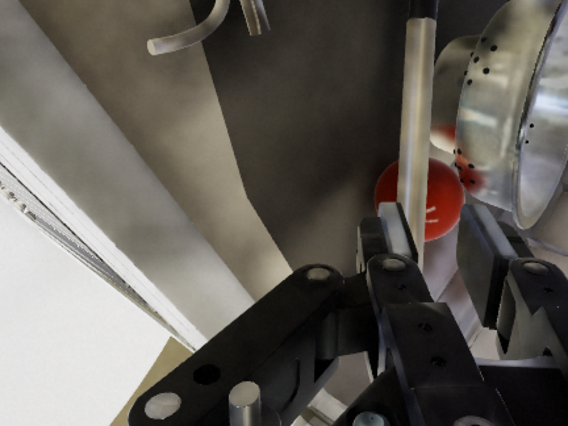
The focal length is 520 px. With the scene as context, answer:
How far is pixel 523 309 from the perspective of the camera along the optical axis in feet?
0.365

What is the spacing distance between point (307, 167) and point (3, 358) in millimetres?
349

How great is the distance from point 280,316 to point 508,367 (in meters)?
0.043

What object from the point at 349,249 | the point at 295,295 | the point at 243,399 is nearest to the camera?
the point at 243,399

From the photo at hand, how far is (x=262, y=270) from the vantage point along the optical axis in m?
0.201

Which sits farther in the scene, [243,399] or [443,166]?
[443,166]

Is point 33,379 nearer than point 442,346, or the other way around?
point 442,346

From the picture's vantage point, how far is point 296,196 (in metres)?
0.203

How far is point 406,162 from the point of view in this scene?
18.9cm

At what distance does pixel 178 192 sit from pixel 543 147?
18.4 centimetres

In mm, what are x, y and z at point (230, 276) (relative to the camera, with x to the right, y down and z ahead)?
(-14, 17, 141)

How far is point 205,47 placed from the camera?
160 mm

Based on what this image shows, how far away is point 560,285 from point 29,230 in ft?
1.297

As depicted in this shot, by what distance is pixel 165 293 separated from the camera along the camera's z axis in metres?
0.128

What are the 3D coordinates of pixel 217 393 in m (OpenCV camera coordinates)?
(-0.011, 0.030, 0.087)

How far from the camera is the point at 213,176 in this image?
0.175 metres

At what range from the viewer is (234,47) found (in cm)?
16.7
